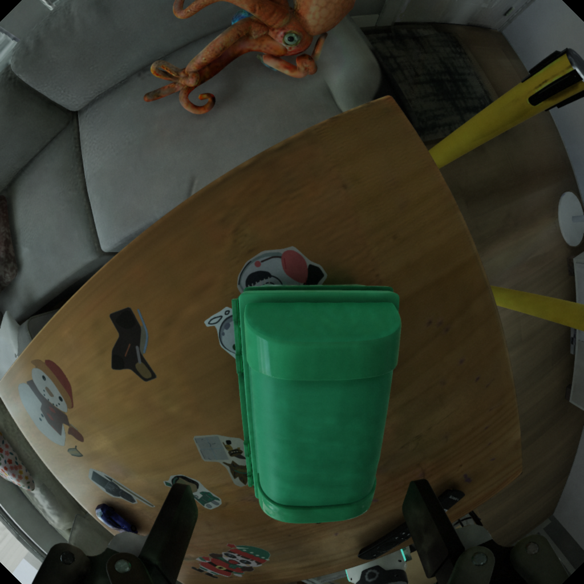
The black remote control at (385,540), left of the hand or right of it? right
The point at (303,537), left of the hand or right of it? right
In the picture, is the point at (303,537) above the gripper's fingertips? no
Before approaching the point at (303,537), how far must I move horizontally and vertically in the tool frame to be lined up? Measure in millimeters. right: 10 mm, down: 233 mm
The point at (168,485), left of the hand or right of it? left
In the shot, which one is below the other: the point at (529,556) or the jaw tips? the point at (529,556)
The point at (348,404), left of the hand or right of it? right
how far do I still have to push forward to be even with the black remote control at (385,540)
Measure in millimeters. about 94 mm
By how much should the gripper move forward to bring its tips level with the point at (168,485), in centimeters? about 10.9 cm
